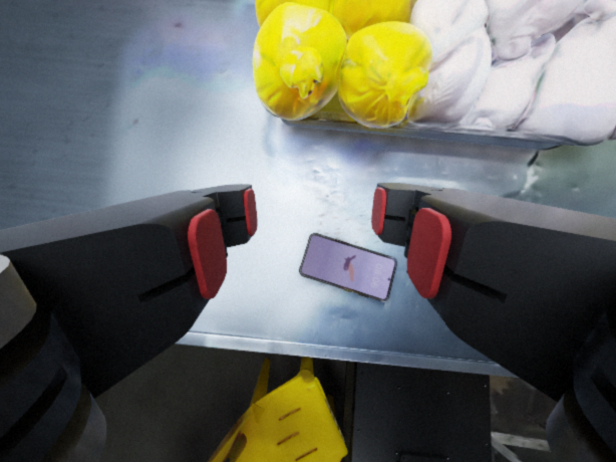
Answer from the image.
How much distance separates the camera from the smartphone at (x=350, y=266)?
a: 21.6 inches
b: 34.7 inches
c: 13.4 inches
c
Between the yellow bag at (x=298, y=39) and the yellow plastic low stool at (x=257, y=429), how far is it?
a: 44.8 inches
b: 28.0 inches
a
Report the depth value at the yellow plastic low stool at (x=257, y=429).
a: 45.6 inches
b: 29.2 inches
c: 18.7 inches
b
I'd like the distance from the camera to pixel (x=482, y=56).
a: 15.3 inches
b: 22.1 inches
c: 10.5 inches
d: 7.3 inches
c
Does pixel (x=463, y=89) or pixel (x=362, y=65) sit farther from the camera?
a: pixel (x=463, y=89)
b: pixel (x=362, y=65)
a
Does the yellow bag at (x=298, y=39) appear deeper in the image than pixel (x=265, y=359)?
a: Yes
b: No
b
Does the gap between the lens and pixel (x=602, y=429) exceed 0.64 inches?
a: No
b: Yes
b
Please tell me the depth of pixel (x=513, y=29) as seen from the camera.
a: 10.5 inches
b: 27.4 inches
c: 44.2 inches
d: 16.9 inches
a
